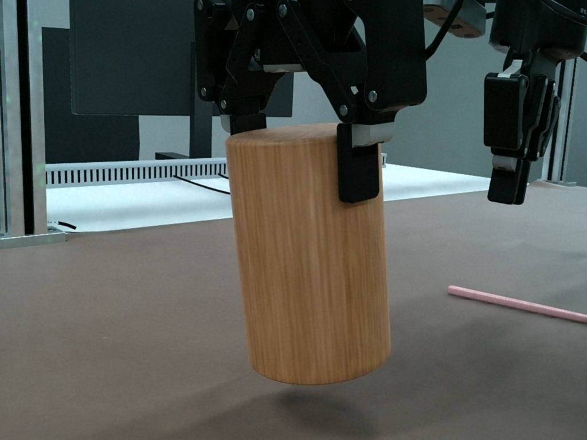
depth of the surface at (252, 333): 35 cm
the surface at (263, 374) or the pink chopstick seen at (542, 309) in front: the surface at (263, 374)
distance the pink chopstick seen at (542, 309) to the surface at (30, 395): 42 cm
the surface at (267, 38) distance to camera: 33 cm
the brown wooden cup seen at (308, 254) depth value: 31 cm
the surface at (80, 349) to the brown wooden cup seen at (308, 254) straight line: 22 cm
